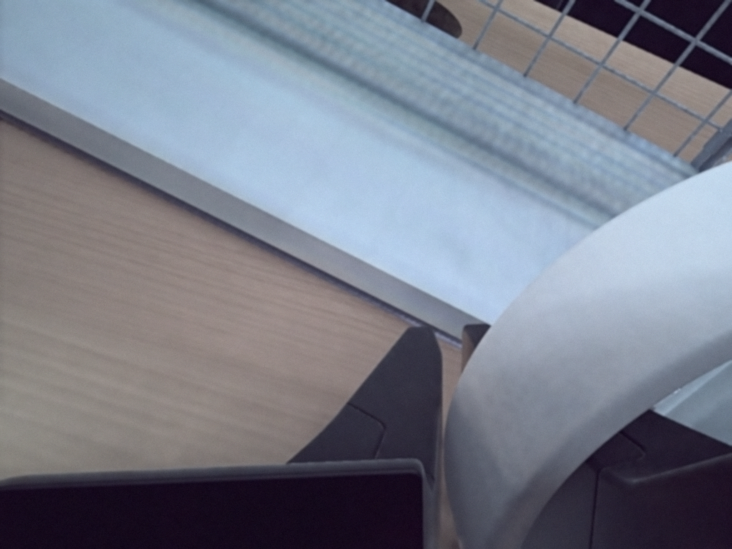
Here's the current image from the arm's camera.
**Is the surface at x=598, y=196 set back farther from the camera than the surface at x=141, y=143? Write 1 for yes and 0 for no.**
1

**In the actual world, the surface at x=598, y=196 is how far from the surface at x=506, y=6? Reply in plain English.**
The estimated distance from the surface at x=506, y=6 to the surface at x=598, y=196 is 18.7 cm.

**Which is farther from the spot the photo was taken from, the surface at x=470, y=454 or the surface at x=701, y=162? Reply in plain English.**
Of the two, the surface at x=470, y=454 and the surface at x=701, y=162, the farther is the surface at x=701, y=162.

**Tell me how far into the scene the surface at x=515, y=308 sits, measured from the camera. Reply in plain English.**
The surface at x=515, y=308 lies at roughly 7.1 cm from the camera.

**Pick the nearer of the surface at x=506, y=6 and the surface at x=620, y=442. Reply in plain English.**
Looking at the surface at x=506, y=6 and the surface at x=620, y=442, what sits nearer the lens is the surface at x=620, y=442.

**I'd like to know the distance between the surface at x=470, y=454 and the surface at x=141, y=143. Reply in plain English.**
Between the surface at x=470, y=454 and the surface at x=141, y=143, the distance is 13.8 cm.

**Judging from the image, how far is the surface at x=701, y=162 from the surface at x=515, y=308? Reply in plain English.**
Measured point to point, the surface at x=701, y=162 and the surface at x=515, y=308 are 26.6 cm apart.

